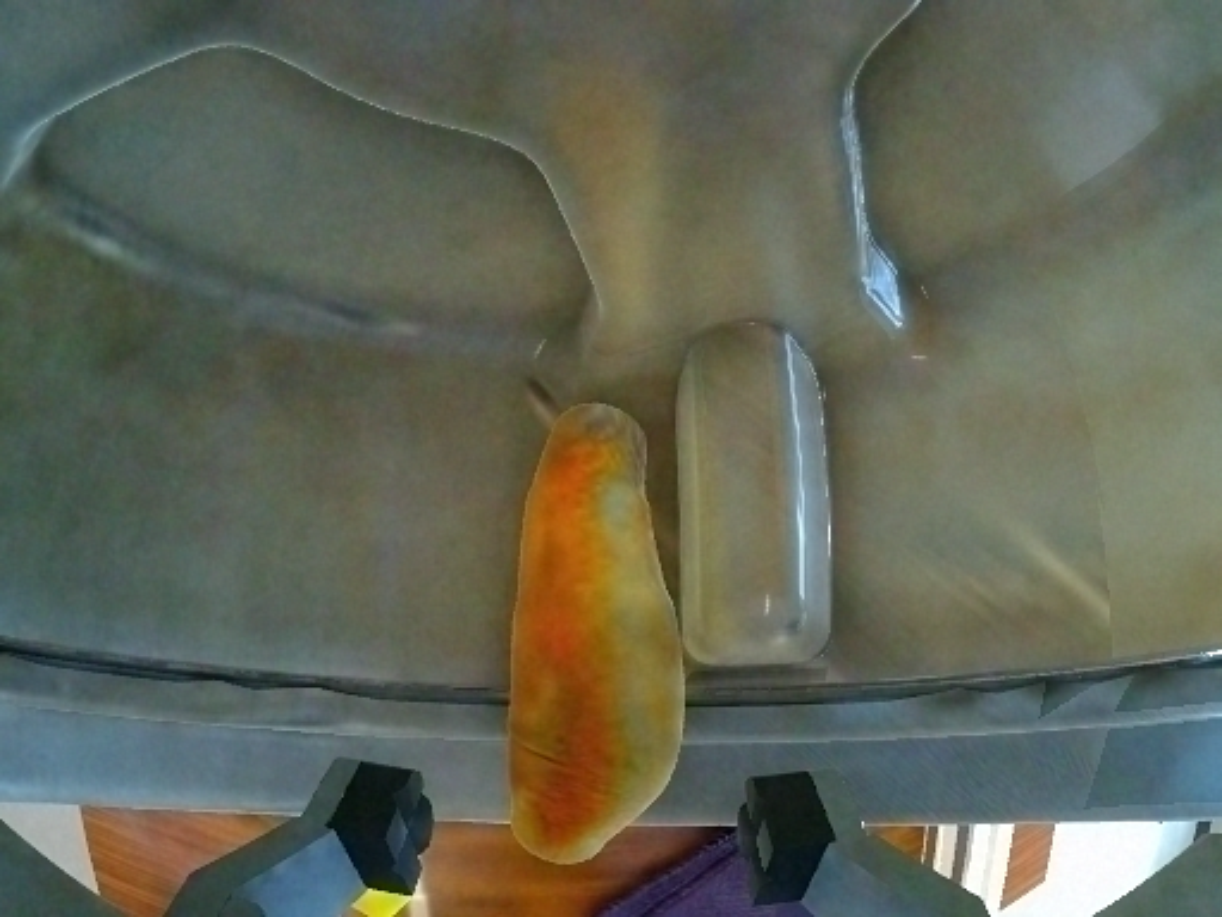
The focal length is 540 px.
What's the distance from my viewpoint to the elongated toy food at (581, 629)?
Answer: 3 inches
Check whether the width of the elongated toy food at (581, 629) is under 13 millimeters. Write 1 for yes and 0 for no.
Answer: 0
